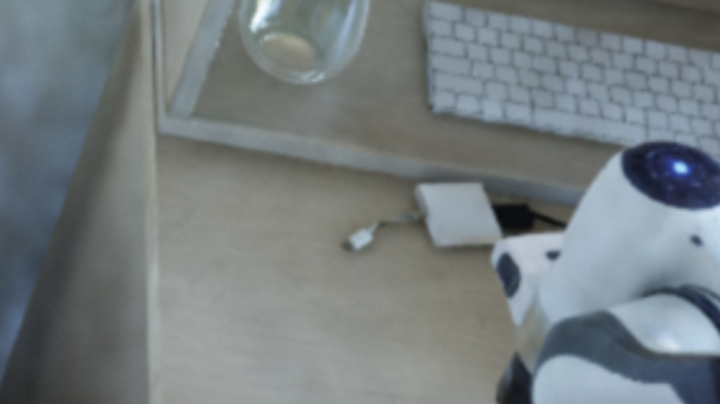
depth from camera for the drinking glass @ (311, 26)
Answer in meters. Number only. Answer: 2.57
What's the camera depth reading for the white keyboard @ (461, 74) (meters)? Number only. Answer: 2.68
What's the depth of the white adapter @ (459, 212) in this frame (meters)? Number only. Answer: 2.60
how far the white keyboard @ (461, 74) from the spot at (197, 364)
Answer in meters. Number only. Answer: 0.38
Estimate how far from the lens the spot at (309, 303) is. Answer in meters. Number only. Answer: 2.50
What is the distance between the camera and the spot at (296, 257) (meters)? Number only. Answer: 2.53
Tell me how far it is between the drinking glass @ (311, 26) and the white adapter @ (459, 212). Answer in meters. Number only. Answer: 0.18
